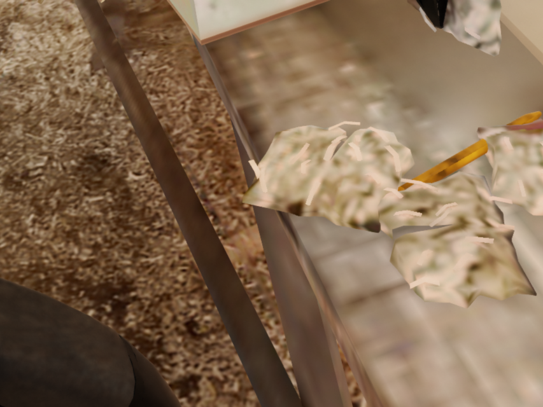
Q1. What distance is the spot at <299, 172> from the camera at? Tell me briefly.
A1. Looks like 15.9 inches.

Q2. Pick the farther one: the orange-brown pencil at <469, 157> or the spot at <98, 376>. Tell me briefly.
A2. Farther: the spot at <98, 376>

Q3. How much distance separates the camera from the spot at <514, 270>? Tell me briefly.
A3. Around 14.1 inches.

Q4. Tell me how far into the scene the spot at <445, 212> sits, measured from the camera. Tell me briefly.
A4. 14.8 inches.

